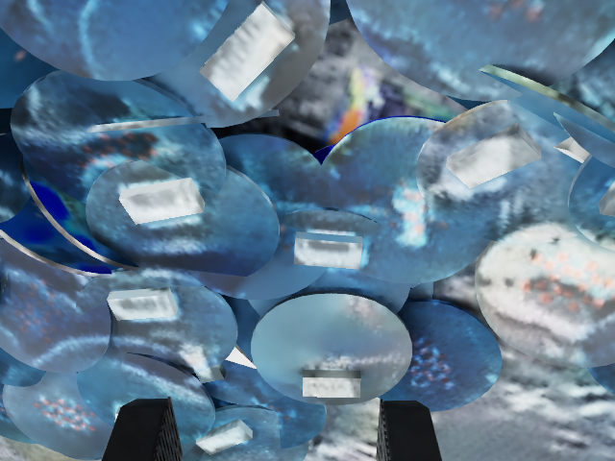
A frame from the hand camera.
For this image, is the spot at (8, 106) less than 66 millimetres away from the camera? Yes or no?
No.
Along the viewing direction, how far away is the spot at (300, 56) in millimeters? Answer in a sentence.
The distance from the camera to the spot at (300, 56) comes out to 82 millimetres.
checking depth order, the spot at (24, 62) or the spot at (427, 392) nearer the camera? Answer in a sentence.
Out of the spot at (24, 62) and the spot at (427, 392), closest to the camera is the spot at (24, 62).
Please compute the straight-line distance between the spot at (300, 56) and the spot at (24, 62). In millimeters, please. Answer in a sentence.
As the crow flies, the spot at (300, 56) to the spot at (24, 62) is 42 millimetres.
